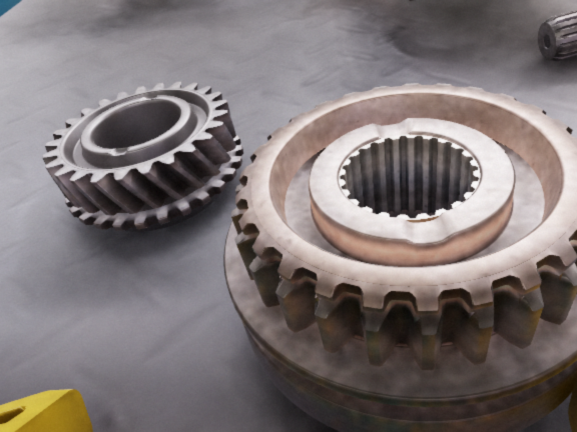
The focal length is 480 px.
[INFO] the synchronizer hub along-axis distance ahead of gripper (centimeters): 0.7
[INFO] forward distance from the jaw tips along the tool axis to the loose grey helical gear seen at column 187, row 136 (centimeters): 9.5
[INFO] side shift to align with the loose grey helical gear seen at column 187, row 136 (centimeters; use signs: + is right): -4.6
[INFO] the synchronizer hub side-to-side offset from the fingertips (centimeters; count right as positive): 2.7
